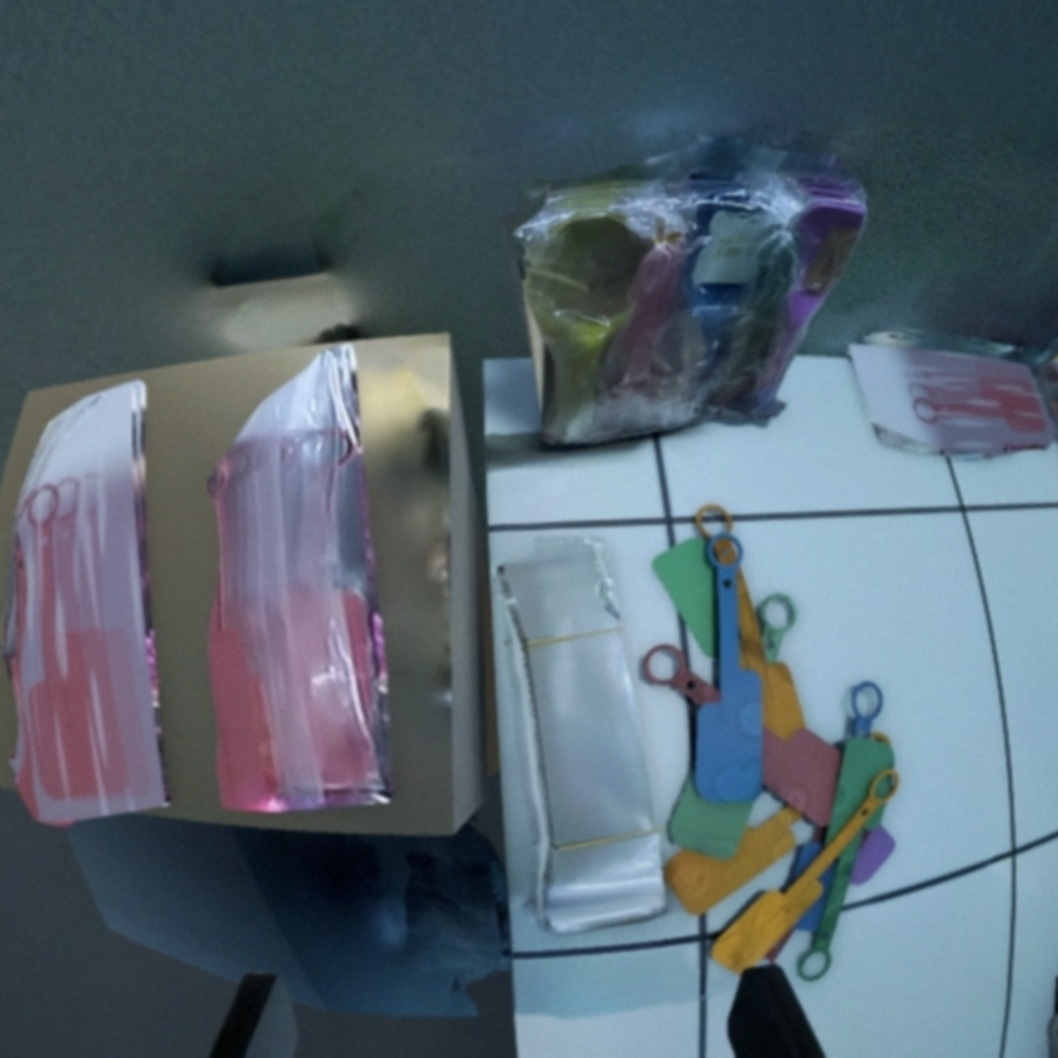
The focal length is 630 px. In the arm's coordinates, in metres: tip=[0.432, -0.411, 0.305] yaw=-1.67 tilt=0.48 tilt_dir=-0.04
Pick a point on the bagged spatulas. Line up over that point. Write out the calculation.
Bagged spatulas: pixel (274, 621)
Spot straight below the gripper: (516, 818)
Offset right in the image ~ -0.133 m
Offset up in the image ~ 0.118 m
Image right, in the arm's axes = (cos(yaw), sin(yaw)) = (cos(-1.67), sin(-1.67)) = (-0.099, -0.995)
Image up, in the arm's axes = (-sin(yaw), cos(yaw)) = (0.995, -0.099)
Move = offset right * image right + offset up * image up = -0.133 * (-0.099, -0.995) + 0.118 * (0.995, -0.099) = (0.131, 0.121) m
Target = tip + move = (0.432, -0.411) + (0.131, 0.121) = (0.563, -0.290) m
Distance to move = sqrt(0.131**2 + 0.121**2) = 0.178 m
Lined up to begin with (within 0.02 m)? 0.178 >= 0.02, so no
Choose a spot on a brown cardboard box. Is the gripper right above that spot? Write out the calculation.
Brown cardboard box: pixel (417, 381)
Spot straight below the gripper: (516, 818)
Offset right in the image ~ -0.060 m
Offset up in the image ~ 0.277 m
Image right, in the arm's axes = (cos(yaw), sin(yaw)) = (cos(-1.67), sin(-1.67)) = (-0.099, -0.995)
Image up, in the arm's axes = (-sin(yaw), cos(yaw)) = (0.995, -0.099)
Move = offset right * image right + offset up * image up = -0.060 * (-0.099, -0.995) + 0.277 * (0.995, -0.099) = (0.282, 0.032) m
Target = tip + move = (0.432, -0.411) + (0.282, 0.032) = (0.714, -0.379) m
Distance to move = sqrt(0.282**2 + 0.032**2) = 0.284 m
Lined up (within 0.02 m)? 0.284 >= 0.02, so no
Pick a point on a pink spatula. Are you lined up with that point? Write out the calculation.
Pink spatula: pixel (790, 761)
Spot straight below the gripper: (516, 818)
Offset right in the image ~ 0.213 m
Offset up in the image ~ 0.031 m
Image right, in the arm's axes = (cos(yaw), sin(yaw)) = (cos(-1.67), sin(-1.67)) = (-0.099, -0.995)
Image up, in the arm's axes = (-sin(yaw), cos(yaw)) = (0.995, -0.099)
Move = offset right * image right + offset up * image up = 0.213 * (-0.099, -0.995) + 0.031 * (0.995, -0.099) = (0.010, -0.215) m
Target = tip + move = (0.432, -0.411) + (0.010, -0.215) = (0.442, -0.626) m
Distance to move = sqrt(0.010**2 + (-0.215)**2) = 0.215 m
Lined up (within 0.02 m)? 0.215 >= 0.02, so no
